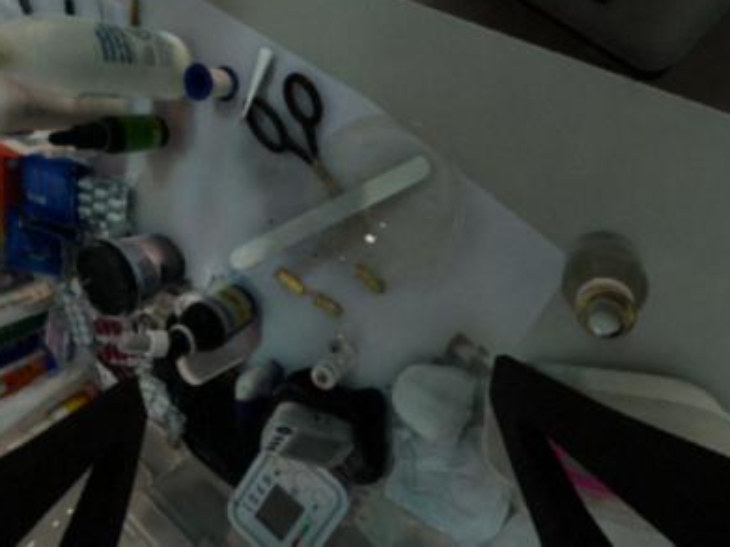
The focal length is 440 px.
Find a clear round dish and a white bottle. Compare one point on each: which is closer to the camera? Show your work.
Clear round dish: pixel (381, 252), depth ~ 34.7 cm
White bottle: pixel (56, 62), depth ~ 30.6 cm
Comparison: 30.6 < 34.7
Closer: white bottle
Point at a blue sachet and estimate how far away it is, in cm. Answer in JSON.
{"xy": [38, 258], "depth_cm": 54.3}
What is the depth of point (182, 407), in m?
0.53
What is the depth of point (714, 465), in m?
0.06
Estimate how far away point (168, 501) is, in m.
0.52
